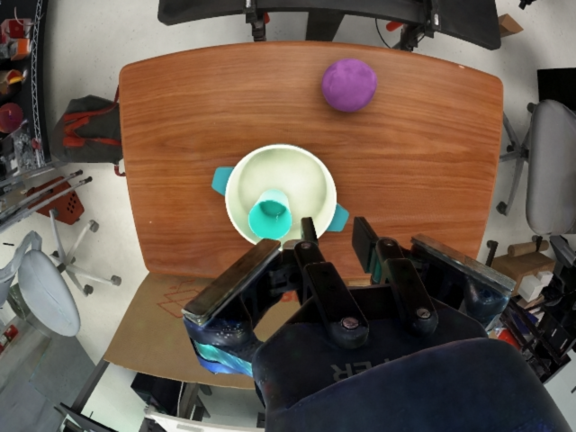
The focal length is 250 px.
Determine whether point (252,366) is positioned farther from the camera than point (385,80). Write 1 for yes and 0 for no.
0

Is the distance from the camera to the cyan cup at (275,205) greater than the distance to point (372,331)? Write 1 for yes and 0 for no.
1

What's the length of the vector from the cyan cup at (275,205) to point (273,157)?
6.4cm.

